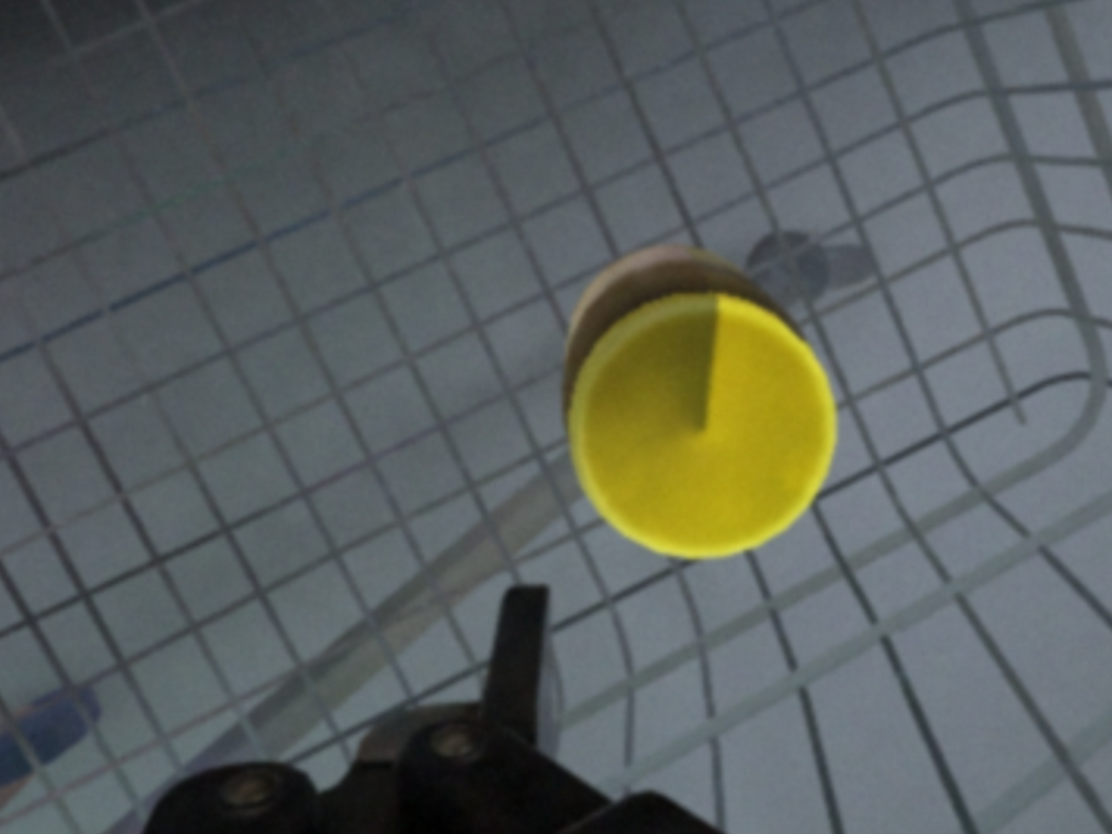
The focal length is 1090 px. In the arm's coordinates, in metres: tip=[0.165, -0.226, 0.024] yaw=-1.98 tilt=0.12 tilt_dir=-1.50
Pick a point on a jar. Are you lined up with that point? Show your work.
Jar: at (670, 392)
Going straight down, the gripper lands at: (713, 445)
Error right in the image ≈ -0.010 m
Error up in the image ≈ 0.014 m
Image right, in the arm's axes = (cos(yaw), sin(yaw)) = (cos(-1.98), sin(-1.98)) = (-0.398, -0.917)
Image up, in the arm's axes = (-sin(yaw), cos(yaw)) = (0.917, -0.398)
Move = error right × image right + error up × image up = -0.010 × (-0.398, -0.917) + 0.014 × (0.917, -0.398) = (0.017, 0.004) m
Target = tip + move = (0.165, -0.226) + (0.017, 0.004) = (0.182, -0.222) m
Distance to move = √(0.017² + 0.004²) = 0.017 m
Lined up (within 0.02 m)? 0.017 < 0.02, so yes
